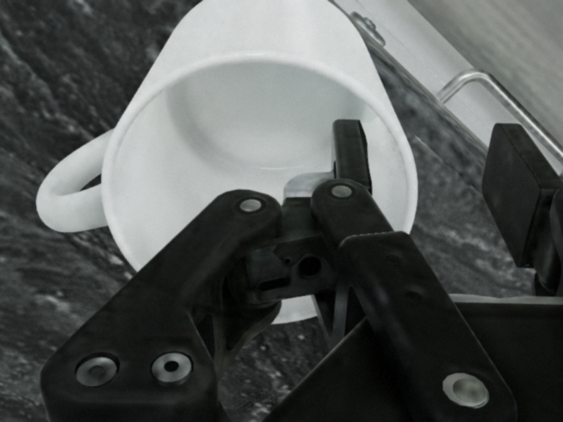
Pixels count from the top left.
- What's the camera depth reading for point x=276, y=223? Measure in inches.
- 4.7 in
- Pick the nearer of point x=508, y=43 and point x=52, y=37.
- point x=52, y=37
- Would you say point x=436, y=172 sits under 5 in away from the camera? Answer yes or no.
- no
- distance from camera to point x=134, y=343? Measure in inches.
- 3.4 in
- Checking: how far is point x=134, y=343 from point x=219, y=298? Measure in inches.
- 0.9 in
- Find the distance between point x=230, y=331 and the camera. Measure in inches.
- 4.8 in
